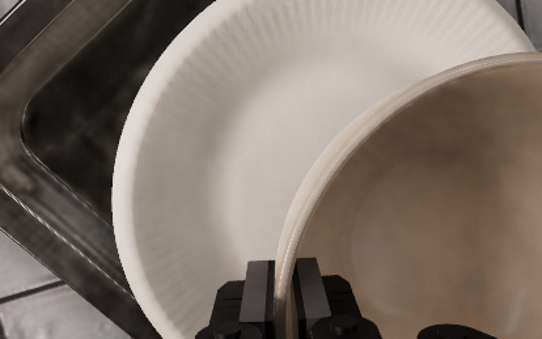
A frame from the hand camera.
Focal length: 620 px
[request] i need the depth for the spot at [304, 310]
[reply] The spot at [304, 310] sits about 123 millimeters away.
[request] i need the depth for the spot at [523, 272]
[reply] The spot at [523, 272] sits about 197 millimeters away.
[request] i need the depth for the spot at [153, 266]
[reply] The spot at [153, 266] sits about 222 millimeters away.
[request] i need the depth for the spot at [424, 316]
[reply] The spot at [424, 316] sits about 197 millimeters away.
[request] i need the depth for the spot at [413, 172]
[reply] The spot at [413, 172] sits about 187 millimeters away.
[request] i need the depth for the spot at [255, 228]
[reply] The spot at [255, 228] sits about 239 millimeters away.
